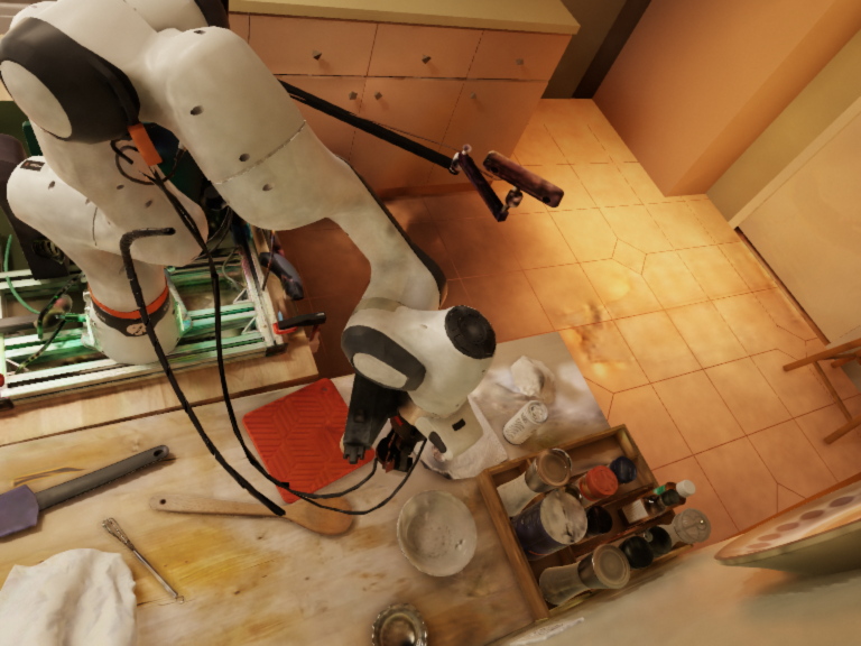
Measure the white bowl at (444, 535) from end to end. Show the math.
Physical span ~ 14.4 cm
Edges: (406, 502), (468, 564)
Span in the image = sqrt((468 - 406)**2 + (564 - 502)**2) = 88 px
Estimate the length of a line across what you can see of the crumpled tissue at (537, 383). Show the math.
Physical span ~ 12.1 cm
Edges: (515, 361), (554, 400)
Span in the image = sqrt((554 - 515)**2 + (400 - 361)**2) = 55 px
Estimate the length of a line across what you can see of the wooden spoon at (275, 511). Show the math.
Physical span ~ 31.5 cm
Edges: (159, 494), (350, 522)
Span in the image = sqrt((350 - 159)**2 + (522 - 494)**2) = 193 px
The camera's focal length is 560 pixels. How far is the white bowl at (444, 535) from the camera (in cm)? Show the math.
Distance from the camera = focal length * physical span / span in the image = 560 * 14.4 / 88 = 91.6 cm
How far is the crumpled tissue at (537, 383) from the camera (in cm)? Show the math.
Distance from the camera = focal length * physical span / span in the image = 560 * 12.1 / 55 = 123.2 cm
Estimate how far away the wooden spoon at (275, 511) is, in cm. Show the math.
Distance from the camera = focal length * physical span / span in the image = 560 * 31.5 / 193 = 91.4 cm
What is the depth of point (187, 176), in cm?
119.3
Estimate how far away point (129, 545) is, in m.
0.848
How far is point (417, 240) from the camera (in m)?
2.659
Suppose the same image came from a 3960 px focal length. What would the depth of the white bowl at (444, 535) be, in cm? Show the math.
Distance from the camera = focal length * physical span / span in the image = 3960 * 14.4 / 88 = 648.0 cm
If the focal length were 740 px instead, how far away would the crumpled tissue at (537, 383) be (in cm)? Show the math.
Distance from the camera = focal length * physical span / span in the image = 740 * 12.1 / 55 = 162.8 cm
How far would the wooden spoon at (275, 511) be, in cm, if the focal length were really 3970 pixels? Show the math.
Distance from the camera = focal length * physical span / span in the image = 3970 * 31.5 / 193 = 648.0 cm
